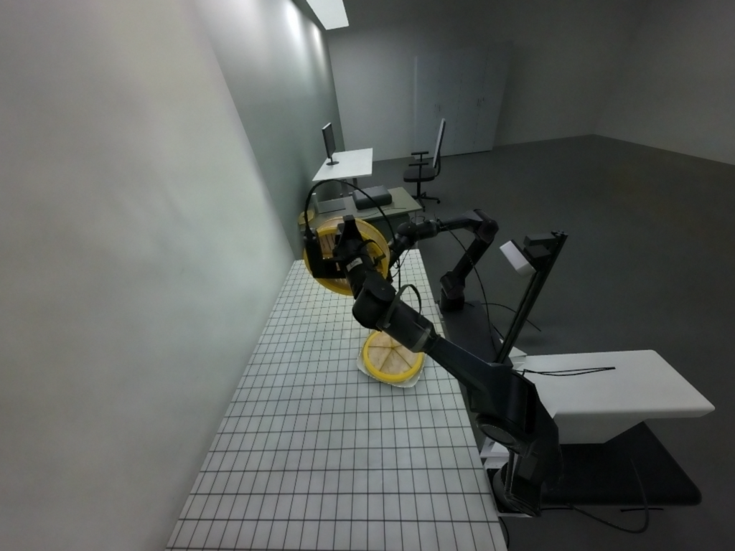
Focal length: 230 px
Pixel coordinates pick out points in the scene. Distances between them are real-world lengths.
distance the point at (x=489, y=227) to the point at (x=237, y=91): 181.8 cm
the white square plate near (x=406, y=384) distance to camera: 77.1 cm
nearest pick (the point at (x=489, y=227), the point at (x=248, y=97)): The point at (x=489, y=227)
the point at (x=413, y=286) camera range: 32.8 cm
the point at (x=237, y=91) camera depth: 151.2 cm
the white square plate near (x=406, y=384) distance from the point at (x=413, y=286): 56.8 cm
